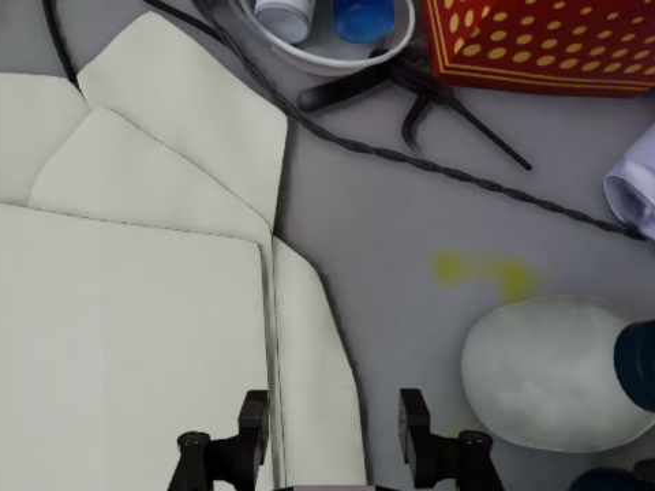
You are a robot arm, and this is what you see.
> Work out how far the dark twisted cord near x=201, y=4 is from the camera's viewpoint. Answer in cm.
The dark twisted cord near x=201, y=4 sits 32.2 cm from the camera.
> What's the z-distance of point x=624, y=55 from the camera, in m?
Point x=624, y=55 appears at a camera distance of 0.367 m.
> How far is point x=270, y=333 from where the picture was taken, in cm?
Relative to the camera, point x=270, y=333 sits at a depth of 29.0 cm.
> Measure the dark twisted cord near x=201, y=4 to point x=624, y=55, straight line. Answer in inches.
Between the dark twisted cord near x=201, y=4 and point x=624, y=55, the distance is 11.8 in.
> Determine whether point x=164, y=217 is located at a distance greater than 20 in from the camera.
no
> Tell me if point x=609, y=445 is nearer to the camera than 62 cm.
yes
